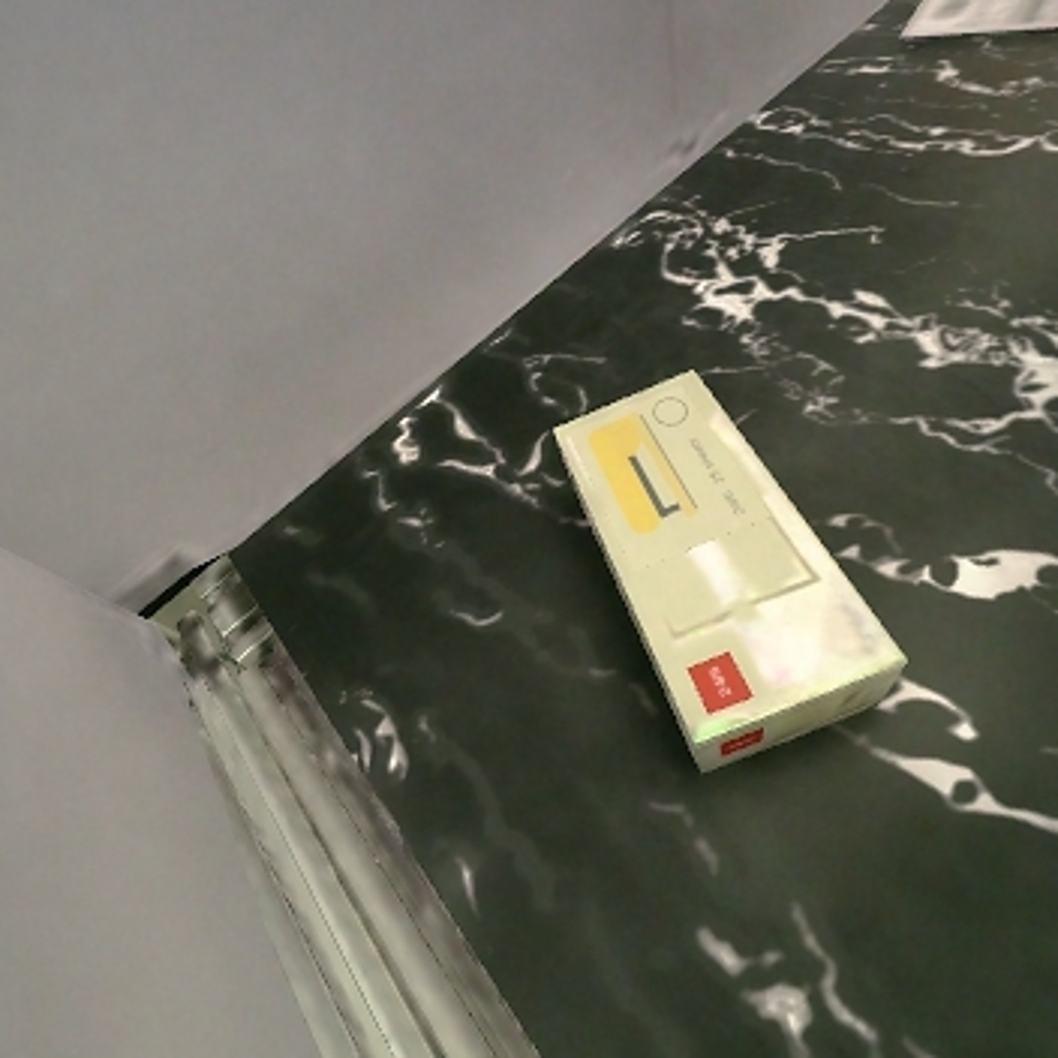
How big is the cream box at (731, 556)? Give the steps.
Actual span: about 11.4 cm
Opposite edges: (656, 385), (810, 732)
Span in pixels = sqrt((810 - 656)^2 + (732 - 385)^2) = 380 px
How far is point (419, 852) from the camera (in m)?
0.174
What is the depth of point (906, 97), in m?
0.313
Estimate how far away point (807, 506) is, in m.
0.200
